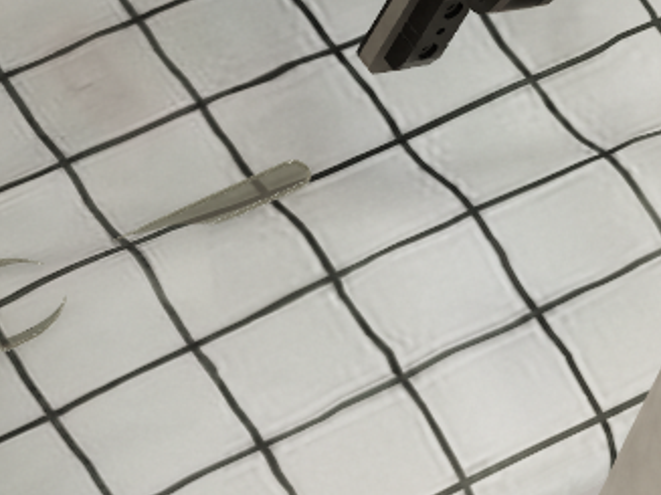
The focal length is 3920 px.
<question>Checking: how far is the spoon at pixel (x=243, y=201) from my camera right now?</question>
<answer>1.17 meters.</answer>
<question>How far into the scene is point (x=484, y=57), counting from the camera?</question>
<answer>1.22 meters.</answer>
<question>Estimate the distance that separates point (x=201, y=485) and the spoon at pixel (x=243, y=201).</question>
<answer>0.10 meters.</answer>
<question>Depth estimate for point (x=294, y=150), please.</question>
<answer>1.19 meters.</answer>
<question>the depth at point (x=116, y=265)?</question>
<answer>1.15 meters.</answer>
